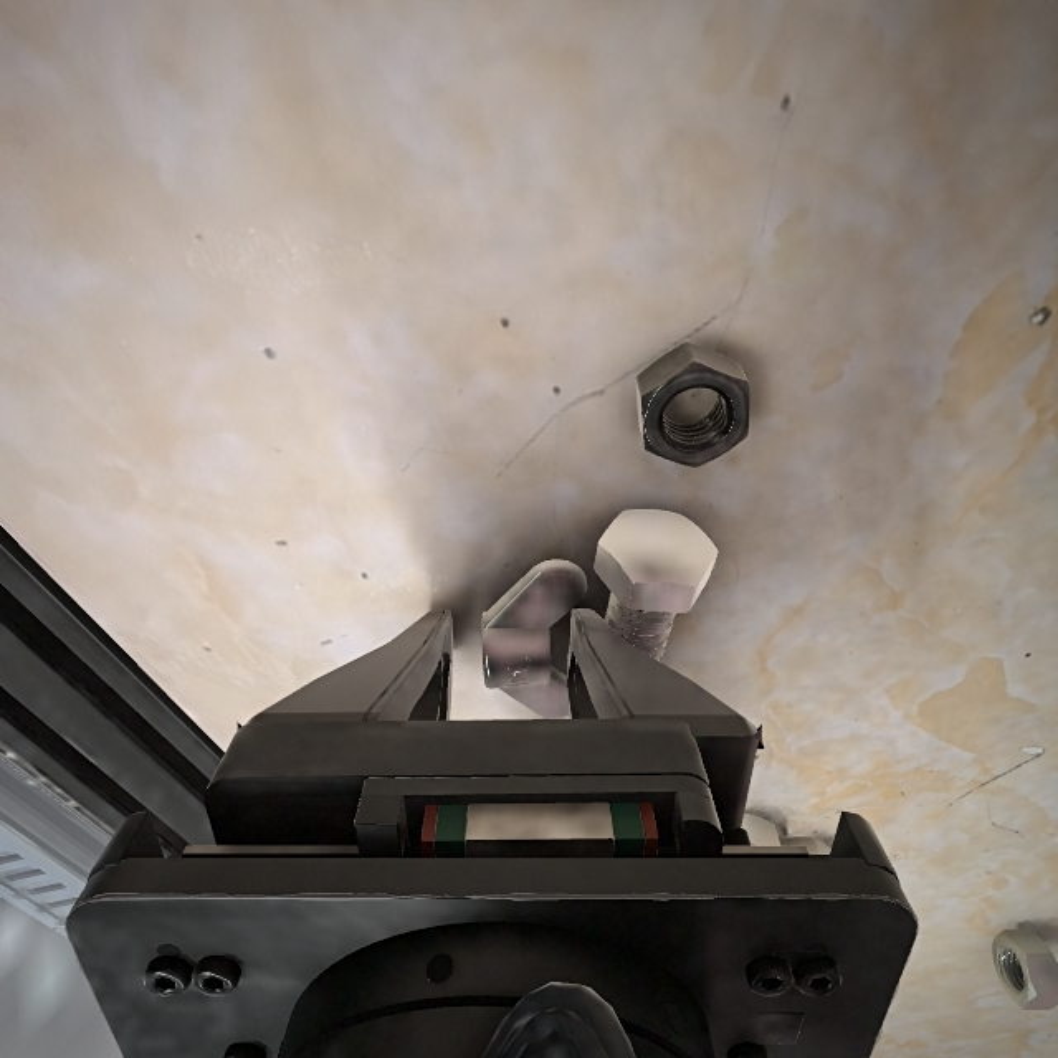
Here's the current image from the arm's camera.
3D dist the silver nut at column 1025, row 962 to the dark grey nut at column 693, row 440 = 0.268 m
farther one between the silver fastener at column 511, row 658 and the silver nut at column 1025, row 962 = the silver nut
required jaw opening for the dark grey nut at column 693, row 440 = 0.021 m
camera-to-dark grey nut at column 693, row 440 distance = 0.144 m
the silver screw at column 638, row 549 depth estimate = 0.153 m
